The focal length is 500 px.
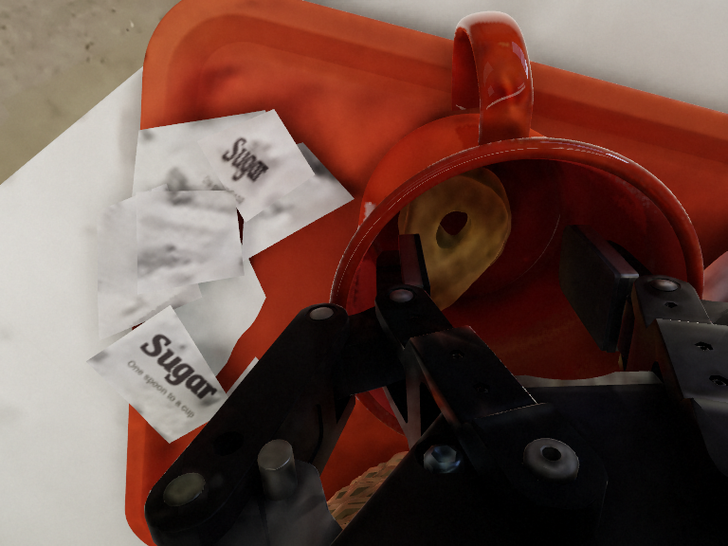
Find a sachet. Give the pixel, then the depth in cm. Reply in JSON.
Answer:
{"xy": [199, 252], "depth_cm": 18.3}

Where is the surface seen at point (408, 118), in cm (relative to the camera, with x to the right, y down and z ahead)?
(1.6, -5.5, 17.9)

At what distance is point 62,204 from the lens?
0.648ft

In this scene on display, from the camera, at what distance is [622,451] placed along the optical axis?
73 millimetres

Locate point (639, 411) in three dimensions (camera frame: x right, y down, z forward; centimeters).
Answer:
(4.4, 2.2, 7.9)

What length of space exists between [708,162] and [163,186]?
196 mm

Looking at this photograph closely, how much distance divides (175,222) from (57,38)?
3.516 feet

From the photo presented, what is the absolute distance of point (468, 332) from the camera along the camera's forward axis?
3.59 inches

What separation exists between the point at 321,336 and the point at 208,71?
0.383 feet

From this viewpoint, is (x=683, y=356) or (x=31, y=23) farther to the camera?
(x=31, y=23)

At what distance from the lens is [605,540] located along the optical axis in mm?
60

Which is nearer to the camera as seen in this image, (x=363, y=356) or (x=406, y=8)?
(x=363, y=356)

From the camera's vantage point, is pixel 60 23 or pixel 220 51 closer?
pixel 220 51

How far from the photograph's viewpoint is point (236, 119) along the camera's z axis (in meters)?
0.162

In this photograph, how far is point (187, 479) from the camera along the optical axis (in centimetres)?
7.1

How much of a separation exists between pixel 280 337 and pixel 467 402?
0.140 ft

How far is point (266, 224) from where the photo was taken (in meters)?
0.190

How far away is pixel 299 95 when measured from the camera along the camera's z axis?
0.176 meters
